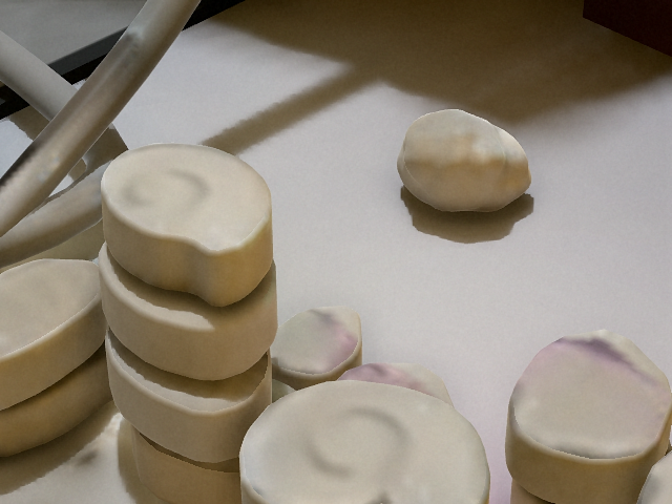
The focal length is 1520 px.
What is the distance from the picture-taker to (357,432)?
41.2 centimetres

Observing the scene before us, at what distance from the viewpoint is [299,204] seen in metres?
0.581

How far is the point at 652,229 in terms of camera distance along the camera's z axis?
1.860 feet

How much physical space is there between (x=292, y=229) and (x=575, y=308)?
11.0 centimetres

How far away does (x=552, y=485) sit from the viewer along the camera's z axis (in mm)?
414

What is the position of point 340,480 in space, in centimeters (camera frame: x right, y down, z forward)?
(0.1, 5.9, 39.6)

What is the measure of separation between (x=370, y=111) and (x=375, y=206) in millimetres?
73

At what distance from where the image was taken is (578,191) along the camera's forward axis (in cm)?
58.9

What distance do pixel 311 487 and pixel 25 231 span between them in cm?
18.4

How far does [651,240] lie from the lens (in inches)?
22.08

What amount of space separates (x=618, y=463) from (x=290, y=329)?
0.403 feet

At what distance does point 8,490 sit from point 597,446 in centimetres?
17.3

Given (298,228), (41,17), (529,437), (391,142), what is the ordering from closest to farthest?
(529,437) < (298,228) < (391,142) < (41,17)

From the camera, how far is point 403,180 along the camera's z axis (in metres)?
0.575

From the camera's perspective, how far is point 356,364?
47.7 cm

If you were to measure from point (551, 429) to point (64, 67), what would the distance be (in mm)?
326

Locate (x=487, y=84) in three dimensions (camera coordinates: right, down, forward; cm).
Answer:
(6.6, -7.3, 66.0)

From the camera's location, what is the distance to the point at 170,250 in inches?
16.61

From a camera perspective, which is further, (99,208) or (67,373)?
(99,208)

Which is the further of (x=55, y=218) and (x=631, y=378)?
(x=55, y=218)

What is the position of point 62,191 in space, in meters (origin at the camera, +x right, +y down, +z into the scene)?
(-0.098, -0.022, 0.545)

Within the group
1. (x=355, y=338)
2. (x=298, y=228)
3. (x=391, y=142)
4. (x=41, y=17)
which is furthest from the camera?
(x=41, y=17)

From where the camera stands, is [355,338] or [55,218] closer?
[355,338]
